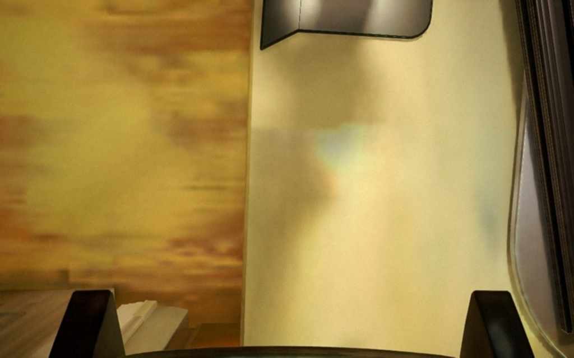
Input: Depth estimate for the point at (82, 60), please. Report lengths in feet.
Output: about 4.0ft
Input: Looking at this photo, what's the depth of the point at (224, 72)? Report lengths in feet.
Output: about 4.0ft
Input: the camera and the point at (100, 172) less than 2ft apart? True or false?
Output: false
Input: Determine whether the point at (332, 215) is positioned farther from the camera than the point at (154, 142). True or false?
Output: false
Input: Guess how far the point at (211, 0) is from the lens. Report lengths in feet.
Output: about 4.0ft
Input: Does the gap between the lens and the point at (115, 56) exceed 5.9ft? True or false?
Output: false
